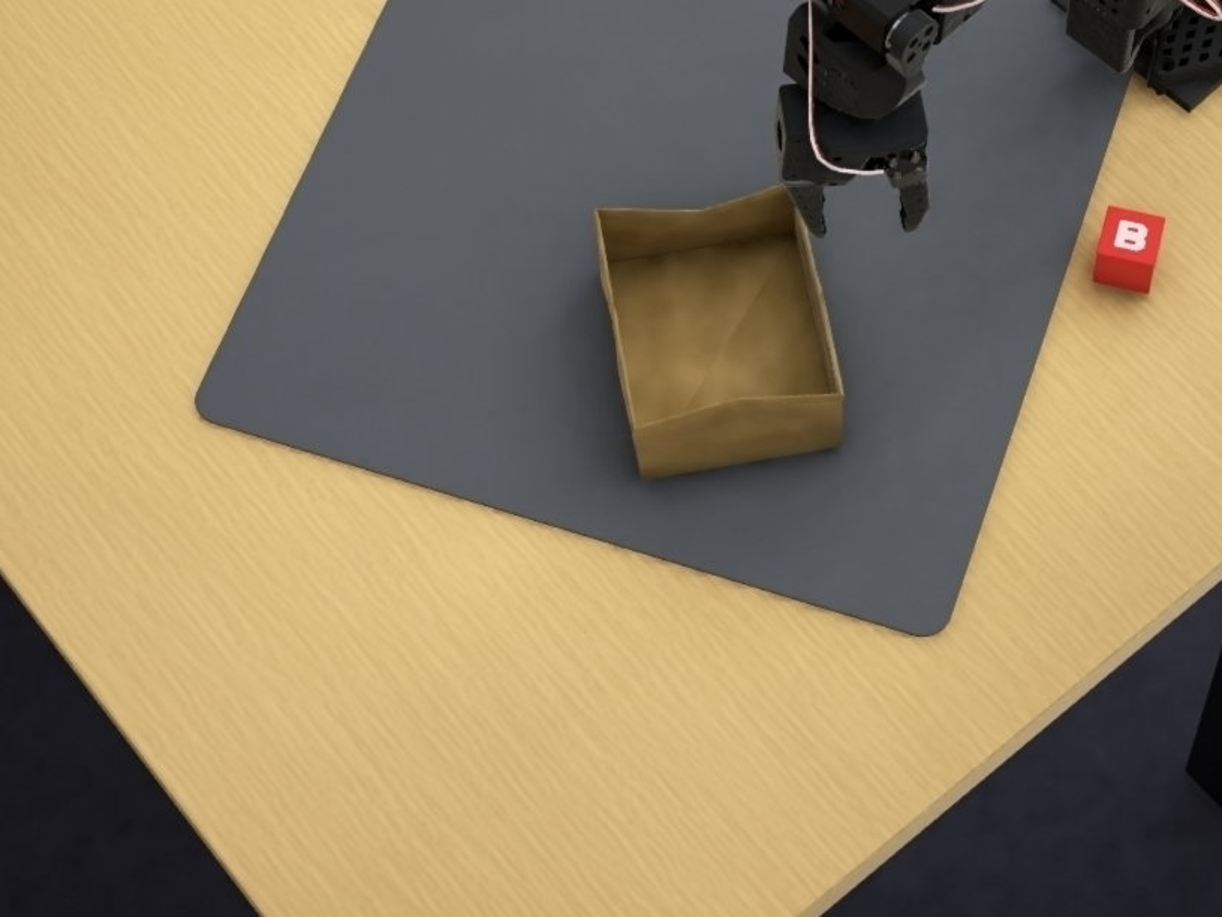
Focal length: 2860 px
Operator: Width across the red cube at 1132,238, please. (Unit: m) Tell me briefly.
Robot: 0.03 meters
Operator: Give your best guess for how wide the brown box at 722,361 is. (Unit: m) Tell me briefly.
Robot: Just about 0.11 meters.
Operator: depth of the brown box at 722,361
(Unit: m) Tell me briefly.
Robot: Its depth is about 1.44 meters.
